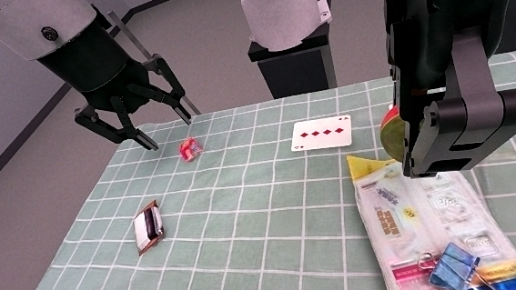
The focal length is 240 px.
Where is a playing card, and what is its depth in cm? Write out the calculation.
Location: (335, 133)
Opposite edges: (293, 136), (351, 129)
Size in the image = √((351 − 293)² + (136 − 129)²) = 58 px
True size ≈ 8.6 cm
Distance from the camera = focal length × true size / size in the image = 240 × 8.6 / 58 = 35.6 cm
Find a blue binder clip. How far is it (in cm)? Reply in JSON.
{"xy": [460, 261], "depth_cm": 16.7}
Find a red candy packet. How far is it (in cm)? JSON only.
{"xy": [189, 151], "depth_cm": 41.3}
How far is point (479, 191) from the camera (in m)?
0.247
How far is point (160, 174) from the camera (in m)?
0.419
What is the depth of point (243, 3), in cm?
46.6
